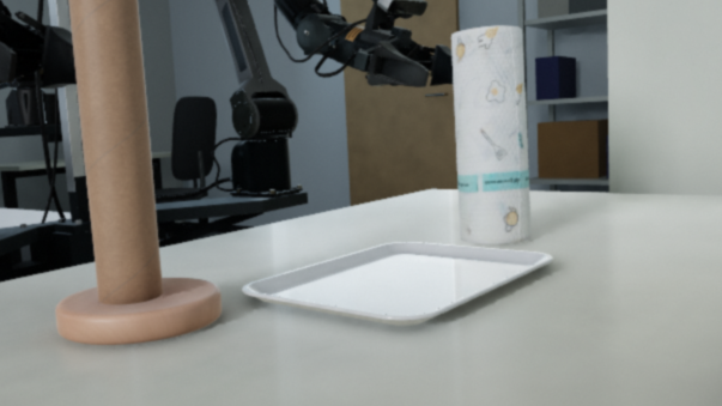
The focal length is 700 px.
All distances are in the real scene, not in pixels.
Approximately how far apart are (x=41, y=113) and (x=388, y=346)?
67.9cm

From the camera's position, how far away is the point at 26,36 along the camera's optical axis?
60.2 centimetres

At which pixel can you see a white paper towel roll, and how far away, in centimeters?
[479,84], 81.2 centimeters

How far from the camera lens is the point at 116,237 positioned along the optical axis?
52.0cm

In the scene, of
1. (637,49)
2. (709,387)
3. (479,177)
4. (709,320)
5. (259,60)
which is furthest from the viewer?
(637,49)

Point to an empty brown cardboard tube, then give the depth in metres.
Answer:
(120,165), 0.514 metres

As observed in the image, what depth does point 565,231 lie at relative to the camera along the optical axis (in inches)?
35.16

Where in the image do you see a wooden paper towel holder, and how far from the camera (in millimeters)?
[171, 310], 509 millimeters

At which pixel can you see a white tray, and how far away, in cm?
[448, 274], 67.2 cm

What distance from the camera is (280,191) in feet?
3.669

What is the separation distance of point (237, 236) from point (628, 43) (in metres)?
0.736

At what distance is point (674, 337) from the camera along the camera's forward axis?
47.5 centimetres

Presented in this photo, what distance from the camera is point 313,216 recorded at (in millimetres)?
1147

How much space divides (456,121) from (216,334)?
0.442m

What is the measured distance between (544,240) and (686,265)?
185mm

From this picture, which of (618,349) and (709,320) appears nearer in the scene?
(618,349)

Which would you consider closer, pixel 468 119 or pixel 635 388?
pixel 635 388

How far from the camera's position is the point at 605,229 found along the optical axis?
0.898 metres

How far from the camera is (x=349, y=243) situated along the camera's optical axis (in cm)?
87.7

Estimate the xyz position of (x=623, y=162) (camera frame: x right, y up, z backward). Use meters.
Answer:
(0.449, 0.070, -1.242)

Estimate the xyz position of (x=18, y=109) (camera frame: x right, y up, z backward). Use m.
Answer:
(-0.764, 0.208, -1.518)
